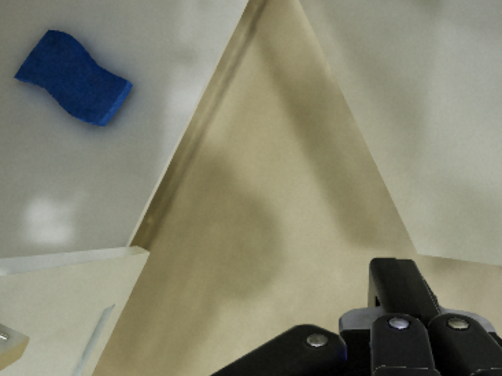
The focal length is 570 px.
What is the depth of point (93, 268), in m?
0.481
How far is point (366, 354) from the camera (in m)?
0.121
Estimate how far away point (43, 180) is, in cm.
67.1
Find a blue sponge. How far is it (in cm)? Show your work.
Position in the image: (85, 78)
Opposite edges: (33, 50), (119, 107)
Size in the image = √((119 − 33)² + (107 − 50)²) = 103 px
Real size ≈ 11.8 cm
Distance from the camera = focal length × real size / size in the image = 570 × 11.8 / 103 = 65.3 cm
